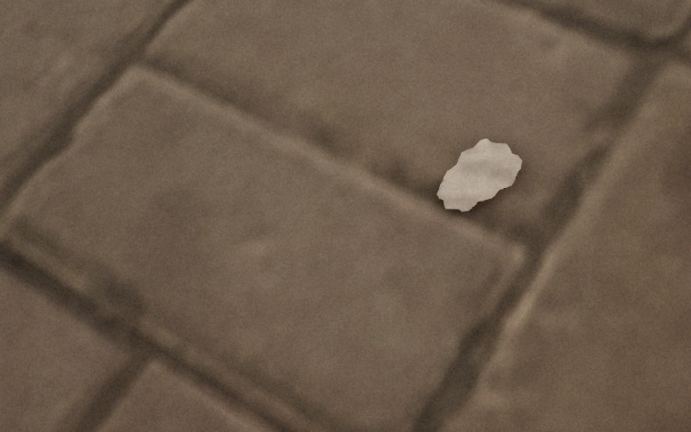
(1) Looking at this photo, what's the depth of the white paper scrap?
1: 65.7cm 2: 35.4cm 3: 121.8cm 4: 19.1cm
Solution: 2
(2) How broad is the white paper scrap?
1: 1.0cm 2: 1.8cm 3: 5.9cm 4: 3.3cm
Solution: 4
